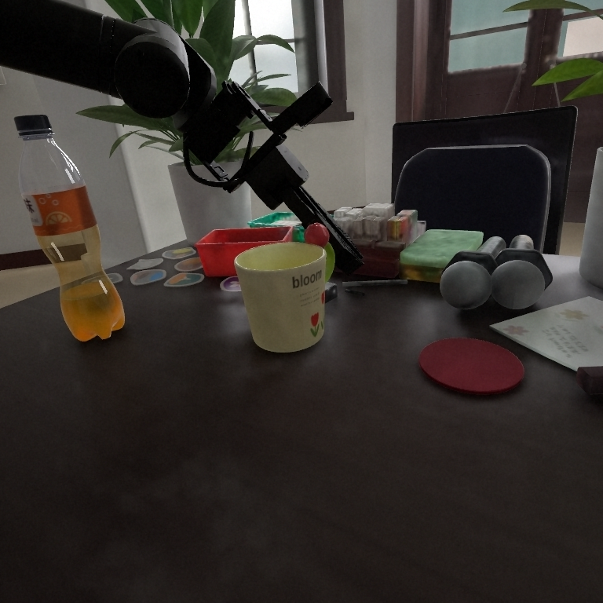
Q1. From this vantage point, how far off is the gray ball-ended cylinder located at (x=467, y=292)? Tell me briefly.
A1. Depth: 17.4 inches.

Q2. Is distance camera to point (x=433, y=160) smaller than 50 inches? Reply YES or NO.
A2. YES

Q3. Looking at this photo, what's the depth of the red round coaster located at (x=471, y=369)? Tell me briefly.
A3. The depth is 14.3 inches.

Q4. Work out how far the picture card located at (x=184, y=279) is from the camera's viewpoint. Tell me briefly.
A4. I'd estimate 25.5 inches.

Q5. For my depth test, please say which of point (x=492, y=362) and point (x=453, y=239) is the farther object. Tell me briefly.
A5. Point (x=453, y=239), by depth.

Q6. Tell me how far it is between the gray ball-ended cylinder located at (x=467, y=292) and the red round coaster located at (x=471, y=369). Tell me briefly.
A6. approx 4.3 inches

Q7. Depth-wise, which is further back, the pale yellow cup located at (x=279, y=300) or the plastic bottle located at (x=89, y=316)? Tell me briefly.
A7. The plastic bottle is deeper.

